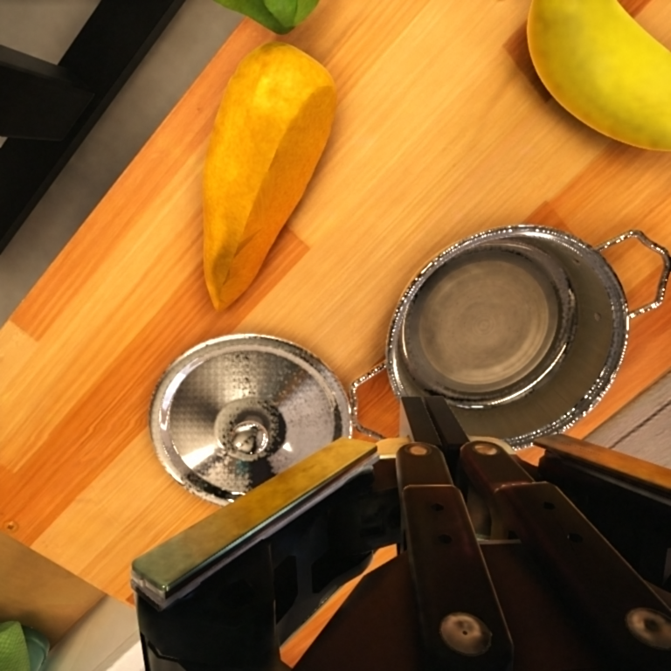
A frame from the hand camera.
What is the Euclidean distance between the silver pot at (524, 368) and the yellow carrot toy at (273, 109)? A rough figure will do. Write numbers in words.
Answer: Sixteen centimetres.
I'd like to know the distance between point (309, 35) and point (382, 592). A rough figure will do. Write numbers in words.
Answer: Nineteen centimetres.
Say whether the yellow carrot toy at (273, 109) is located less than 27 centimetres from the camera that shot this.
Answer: Yes.
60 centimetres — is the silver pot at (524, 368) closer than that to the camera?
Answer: Yes.
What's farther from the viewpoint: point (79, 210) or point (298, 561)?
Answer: Point (79, 210).
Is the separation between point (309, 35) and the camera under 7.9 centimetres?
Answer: No.
